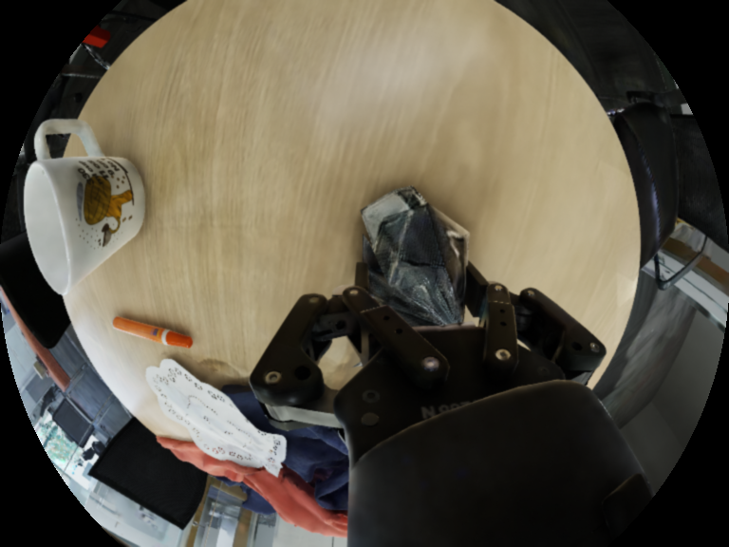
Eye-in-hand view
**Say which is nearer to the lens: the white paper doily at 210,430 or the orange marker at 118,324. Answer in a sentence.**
For the white paper doily at 210,430 versus the orange marker at 118,324, closer to the camera is the orange marker.

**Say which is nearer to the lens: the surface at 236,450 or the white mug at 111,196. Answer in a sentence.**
For the surface at 236,450 versus the white mug at 111,196, closer to the camera is the white mug at 111,196.

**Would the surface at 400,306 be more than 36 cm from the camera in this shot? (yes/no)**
No

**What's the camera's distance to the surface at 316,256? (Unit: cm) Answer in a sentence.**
The camera sees the surface at 316,256 at a depth of 16.9 cm.

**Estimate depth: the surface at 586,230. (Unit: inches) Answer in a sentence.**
The z-distance from the camera to the surface at 586,230 is 6.2 in.

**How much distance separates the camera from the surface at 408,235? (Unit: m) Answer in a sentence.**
From the viewpoint of this photo, the surface at 408,235 is 0.129 m away.

